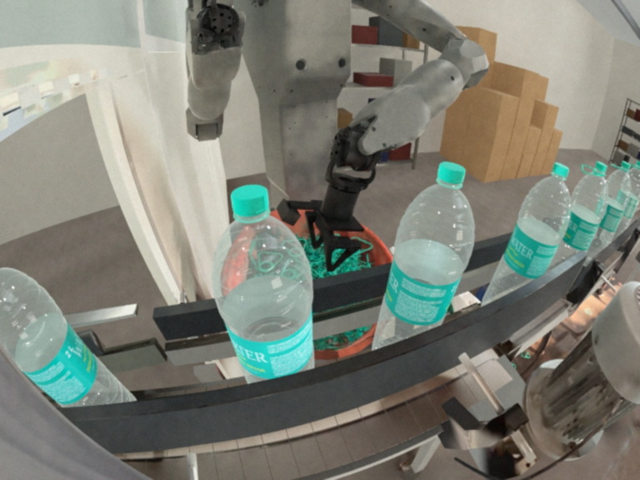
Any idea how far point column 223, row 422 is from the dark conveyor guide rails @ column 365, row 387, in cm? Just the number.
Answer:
17.3
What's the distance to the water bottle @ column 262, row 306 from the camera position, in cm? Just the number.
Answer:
21.9
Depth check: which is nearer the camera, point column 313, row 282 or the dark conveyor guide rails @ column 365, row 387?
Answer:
dark conveyor guide rails @ column 365, row 387
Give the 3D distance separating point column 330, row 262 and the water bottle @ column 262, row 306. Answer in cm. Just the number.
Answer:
29.7
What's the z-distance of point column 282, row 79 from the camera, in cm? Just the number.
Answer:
60.3
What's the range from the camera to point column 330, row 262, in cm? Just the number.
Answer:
50.9
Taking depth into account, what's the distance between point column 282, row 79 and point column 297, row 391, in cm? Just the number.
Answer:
63.7
